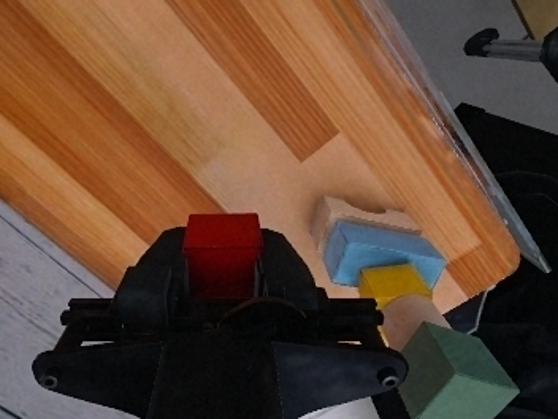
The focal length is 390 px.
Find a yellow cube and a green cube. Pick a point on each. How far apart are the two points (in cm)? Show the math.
Yellow cube: at (379, 283), depth ≈ 21.1 cm
Green cube: at (452, 397), depth ≈ 14.8 cm
Gap across the image ≈ 3.4 cm
Depth gap = 21.1 − 14.8 = 6.3 cm
Distance = √(gap across the image² + depth gap²) = √(3.4² + 6.3²) = 7.2 cm
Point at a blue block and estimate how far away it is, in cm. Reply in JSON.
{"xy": [354, 257], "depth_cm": 22.3}
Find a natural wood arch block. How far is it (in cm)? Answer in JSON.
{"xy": [325, 216], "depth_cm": 25.0}
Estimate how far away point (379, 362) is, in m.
0.105
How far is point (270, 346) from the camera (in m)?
0.101
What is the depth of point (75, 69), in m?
0.234
